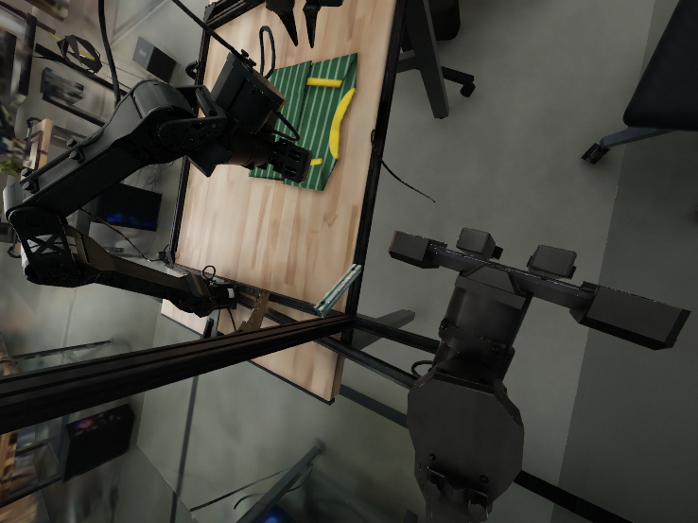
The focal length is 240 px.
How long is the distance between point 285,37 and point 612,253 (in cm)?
138.1

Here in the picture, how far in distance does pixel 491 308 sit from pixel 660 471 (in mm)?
1389

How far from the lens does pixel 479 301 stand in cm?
18.9

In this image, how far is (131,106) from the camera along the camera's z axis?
26.3cm

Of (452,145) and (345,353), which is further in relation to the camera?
(452,145)

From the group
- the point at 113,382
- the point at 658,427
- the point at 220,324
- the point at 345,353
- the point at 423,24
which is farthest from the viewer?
the point at 658,427

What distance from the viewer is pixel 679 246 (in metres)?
0.867

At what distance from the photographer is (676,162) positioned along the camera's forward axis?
34.79 inches

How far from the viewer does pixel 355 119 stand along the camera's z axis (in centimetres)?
54.0

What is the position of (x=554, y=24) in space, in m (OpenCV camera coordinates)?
(0.933, -1.075, 1.091)

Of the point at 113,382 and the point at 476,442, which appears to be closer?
the point at 476,442

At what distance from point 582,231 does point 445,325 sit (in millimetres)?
1206

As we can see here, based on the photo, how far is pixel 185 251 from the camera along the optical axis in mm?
846

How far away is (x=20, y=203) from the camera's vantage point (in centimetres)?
25.7

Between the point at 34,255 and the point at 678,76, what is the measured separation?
1.326 meters

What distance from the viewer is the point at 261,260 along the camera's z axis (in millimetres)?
657

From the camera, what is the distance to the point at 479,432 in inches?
5.18

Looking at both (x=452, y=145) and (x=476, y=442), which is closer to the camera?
(x=476, y=442)

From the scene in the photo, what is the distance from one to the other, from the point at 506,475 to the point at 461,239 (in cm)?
15.8

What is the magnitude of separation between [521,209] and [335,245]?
1015 millimetres

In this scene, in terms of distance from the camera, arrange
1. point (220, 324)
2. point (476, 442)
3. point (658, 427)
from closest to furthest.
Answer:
point (476, 442) < point (220, 324) < point (658, 427)

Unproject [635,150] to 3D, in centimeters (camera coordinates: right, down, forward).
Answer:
(111.5, -43.1, 93.8)

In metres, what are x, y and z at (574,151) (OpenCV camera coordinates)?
(0.962, -0.467, 1.027)
